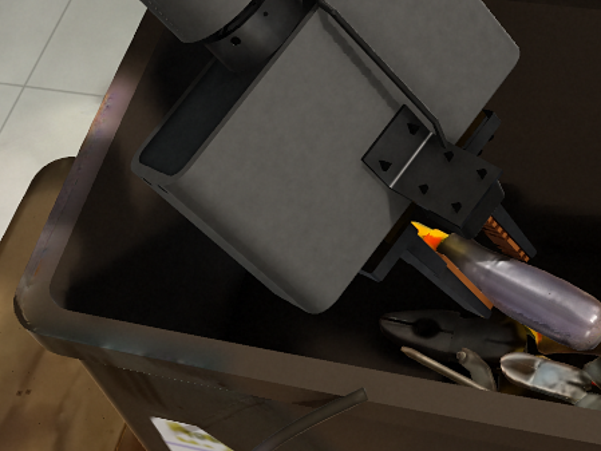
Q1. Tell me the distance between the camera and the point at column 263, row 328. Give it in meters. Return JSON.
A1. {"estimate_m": 0.672}

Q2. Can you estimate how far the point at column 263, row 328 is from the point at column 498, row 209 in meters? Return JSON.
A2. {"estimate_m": 0.217}

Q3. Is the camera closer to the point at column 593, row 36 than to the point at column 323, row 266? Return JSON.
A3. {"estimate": false}

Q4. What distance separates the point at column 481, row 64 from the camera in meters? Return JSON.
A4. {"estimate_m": 0.455}

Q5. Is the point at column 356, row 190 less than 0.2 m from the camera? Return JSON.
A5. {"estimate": false}

